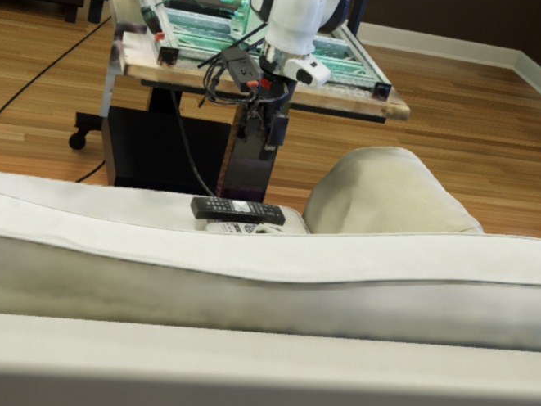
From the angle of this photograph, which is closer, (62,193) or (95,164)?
(62,193)

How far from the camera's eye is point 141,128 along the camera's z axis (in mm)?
2965

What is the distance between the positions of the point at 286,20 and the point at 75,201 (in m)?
0.538

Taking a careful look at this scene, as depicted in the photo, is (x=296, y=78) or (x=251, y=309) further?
(x=296, y=78)

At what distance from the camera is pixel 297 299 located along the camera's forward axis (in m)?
1.141

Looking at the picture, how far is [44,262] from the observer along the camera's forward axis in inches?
42.25

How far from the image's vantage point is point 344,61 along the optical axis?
85.83 inches

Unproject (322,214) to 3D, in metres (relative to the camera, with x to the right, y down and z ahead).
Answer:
(0.108, 0.023, 2.075)

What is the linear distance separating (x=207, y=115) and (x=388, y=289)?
8.719 ft

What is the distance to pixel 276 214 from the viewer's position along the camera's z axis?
77.50 inches

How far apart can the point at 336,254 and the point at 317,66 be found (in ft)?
2.140

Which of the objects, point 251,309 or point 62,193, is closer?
point 251,309

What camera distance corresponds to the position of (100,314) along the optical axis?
110.7 cm

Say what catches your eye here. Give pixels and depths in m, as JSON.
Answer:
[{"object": "black handset", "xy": [261, 214], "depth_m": 1.948}]

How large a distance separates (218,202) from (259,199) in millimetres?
265

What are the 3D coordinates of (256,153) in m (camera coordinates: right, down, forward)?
(-0.030, -0.106, 2.124)

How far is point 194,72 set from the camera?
6.568ft

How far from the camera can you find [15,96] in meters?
3.460
